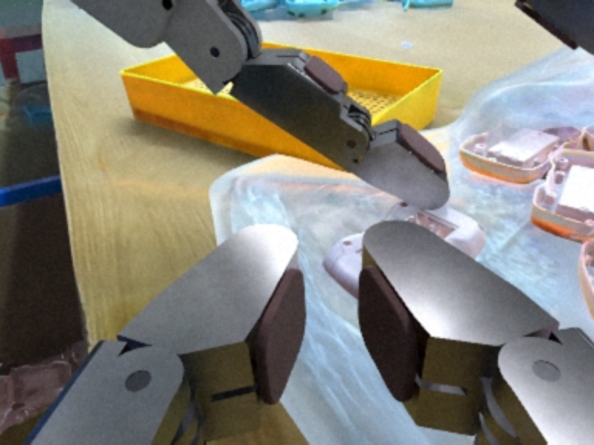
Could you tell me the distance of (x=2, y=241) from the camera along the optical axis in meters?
0.637

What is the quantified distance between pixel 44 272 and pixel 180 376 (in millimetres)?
727

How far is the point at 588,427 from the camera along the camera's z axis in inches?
2.89

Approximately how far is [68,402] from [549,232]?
23.7 cm

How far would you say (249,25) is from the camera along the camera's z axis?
0.228m

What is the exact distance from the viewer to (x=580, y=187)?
25.2 cm

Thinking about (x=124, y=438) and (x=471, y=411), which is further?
(x=471, y=411)

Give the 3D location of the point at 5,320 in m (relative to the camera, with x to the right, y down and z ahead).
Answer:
(-0.464, 0.157, 0.721)

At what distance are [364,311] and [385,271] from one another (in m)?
0.019

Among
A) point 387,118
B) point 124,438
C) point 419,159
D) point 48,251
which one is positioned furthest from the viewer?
point 48,251

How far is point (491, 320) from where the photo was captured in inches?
3.81

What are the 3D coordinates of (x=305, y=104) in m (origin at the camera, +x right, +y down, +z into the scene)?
(0.004, -0.059, 0.220)

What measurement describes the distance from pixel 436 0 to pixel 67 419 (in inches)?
34.62

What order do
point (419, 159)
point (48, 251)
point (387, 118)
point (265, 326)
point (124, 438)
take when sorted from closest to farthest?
point (124, 438)
point (265, 326)
point (419, 159)
point (387, 118)
point (48, 251)

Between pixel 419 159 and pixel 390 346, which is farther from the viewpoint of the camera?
pixel 419 159

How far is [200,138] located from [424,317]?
308 millimetres

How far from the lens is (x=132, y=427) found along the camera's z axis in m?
0.079

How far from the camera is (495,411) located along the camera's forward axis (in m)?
0.090

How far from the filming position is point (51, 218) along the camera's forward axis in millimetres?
648

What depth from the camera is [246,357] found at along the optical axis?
0.325 feet

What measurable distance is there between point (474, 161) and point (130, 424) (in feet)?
0.875

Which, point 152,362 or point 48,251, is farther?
point 48,251

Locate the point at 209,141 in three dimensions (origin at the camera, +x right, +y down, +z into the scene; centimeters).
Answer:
(-7.2, -6.7, 36.6)
